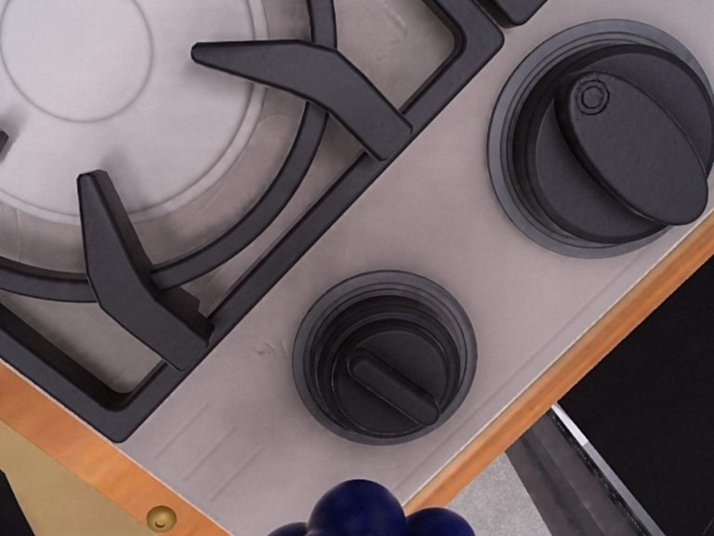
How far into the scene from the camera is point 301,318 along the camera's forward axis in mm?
194

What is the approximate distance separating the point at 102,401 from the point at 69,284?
3.5 centimetres

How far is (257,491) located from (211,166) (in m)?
0.096

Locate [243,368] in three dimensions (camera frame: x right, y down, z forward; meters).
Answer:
(-0.032, 0.028, 0.196)

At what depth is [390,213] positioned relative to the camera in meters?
0.188

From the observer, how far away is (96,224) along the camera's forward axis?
16.1 centimetres

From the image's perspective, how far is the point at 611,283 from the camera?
19.8 centimetres

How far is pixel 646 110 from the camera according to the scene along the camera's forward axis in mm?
164

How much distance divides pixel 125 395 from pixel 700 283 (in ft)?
1.235

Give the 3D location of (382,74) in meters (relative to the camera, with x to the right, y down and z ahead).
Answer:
(0.007, -0.049, 0.179)

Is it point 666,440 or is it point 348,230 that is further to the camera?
point 666,440

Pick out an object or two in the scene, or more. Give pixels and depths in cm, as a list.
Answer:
- knob (358, 337): 18.0 cm

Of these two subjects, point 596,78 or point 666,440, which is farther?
point 666,440

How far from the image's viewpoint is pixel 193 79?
0.554 feet

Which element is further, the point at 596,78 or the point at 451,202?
the point at 451,202

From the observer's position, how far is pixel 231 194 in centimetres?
18.4

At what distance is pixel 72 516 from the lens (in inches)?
12.62

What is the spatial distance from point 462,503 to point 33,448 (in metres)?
0.674
